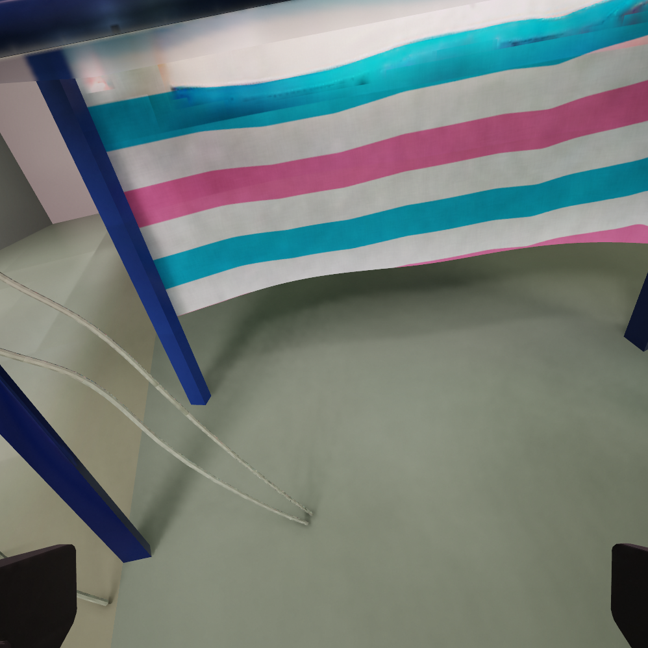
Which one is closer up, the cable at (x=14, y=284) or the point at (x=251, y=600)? The cable at (x=14, y=284).
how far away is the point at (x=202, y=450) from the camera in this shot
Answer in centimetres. Roughly 84.9 centimetres.
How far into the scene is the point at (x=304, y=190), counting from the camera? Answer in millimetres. The camera is 822 millimetres from the point at (x=304, y=190).
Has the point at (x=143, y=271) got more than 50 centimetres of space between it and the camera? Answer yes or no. yes
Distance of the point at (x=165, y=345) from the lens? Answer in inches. That's 34.2 inches.
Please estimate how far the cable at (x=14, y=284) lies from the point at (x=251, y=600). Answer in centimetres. About 56.4 centimetres, straight-line.
